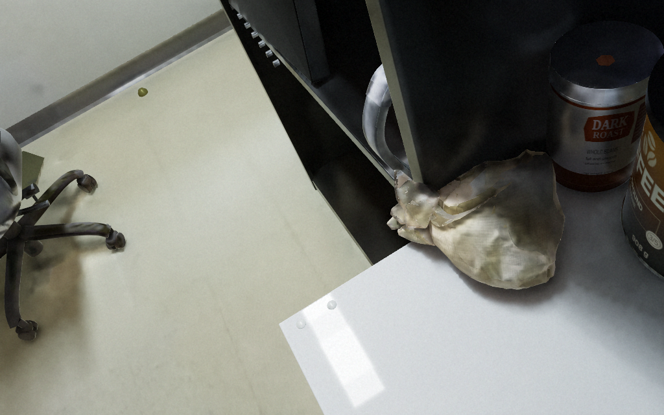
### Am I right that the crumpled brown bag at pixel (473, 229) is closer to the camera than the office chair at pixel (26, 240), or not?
yes

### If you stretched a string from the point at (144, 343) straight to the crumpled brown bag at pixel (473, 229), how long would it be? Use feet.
roughly 4.5 feet

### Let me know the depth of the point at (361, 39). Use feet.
roughly 3.3 feet

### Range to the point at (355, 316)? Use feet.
roughly 1.8 feet

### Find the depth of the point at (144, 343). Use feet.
roughly 5.3 feet

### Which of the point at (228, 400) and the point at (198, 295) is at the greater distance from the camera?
the point at (198, 295)

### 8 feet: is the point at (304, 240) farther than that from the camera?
no

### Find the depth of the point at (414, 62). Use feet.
roughly 1.4 feet

